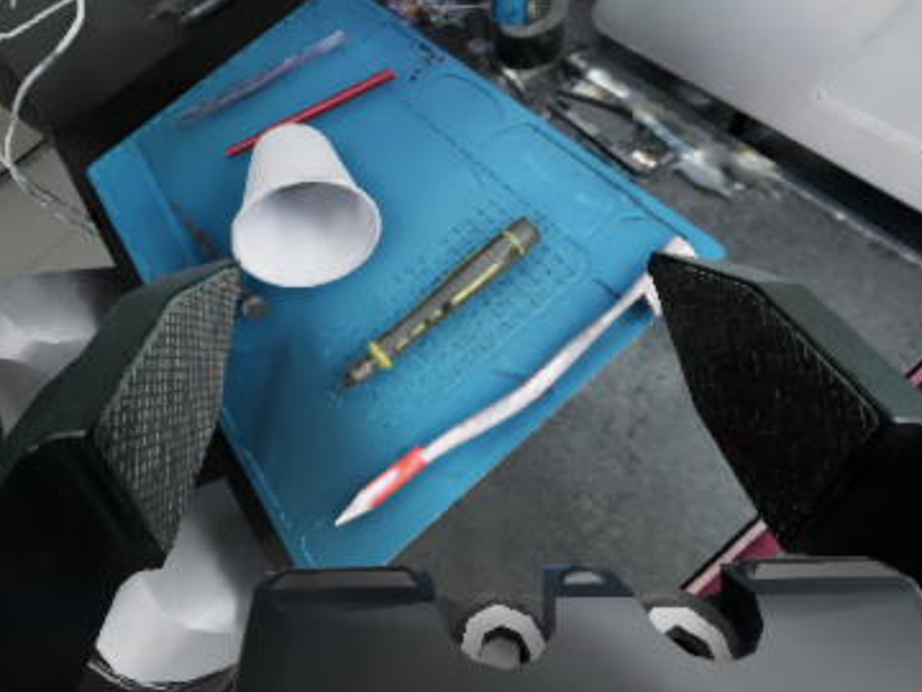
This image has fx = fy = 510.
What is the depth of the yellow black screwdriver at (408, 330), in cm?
23.8
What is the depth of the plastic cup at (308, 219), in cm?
26.4
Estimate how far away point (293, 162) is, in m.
0.234
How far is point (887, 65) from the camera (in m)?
0.202
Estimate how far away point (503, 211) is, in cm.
26.3
